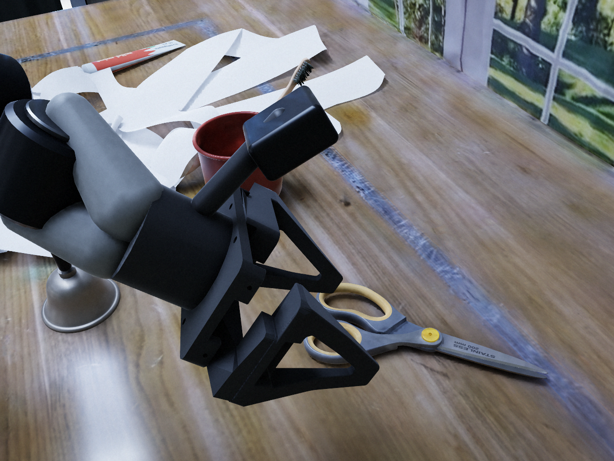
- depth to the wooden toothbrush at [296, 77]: 632 millimeters
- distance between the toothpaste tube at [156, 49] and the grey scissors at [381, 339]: 705 millimeters
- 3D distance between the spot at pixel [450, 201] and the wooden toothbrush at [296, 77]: 213 millimeters
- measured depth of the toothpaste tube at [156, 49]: 1003 millimeters
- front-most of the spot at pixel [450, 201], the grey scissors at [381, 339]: The grey scissors at [381, 339]
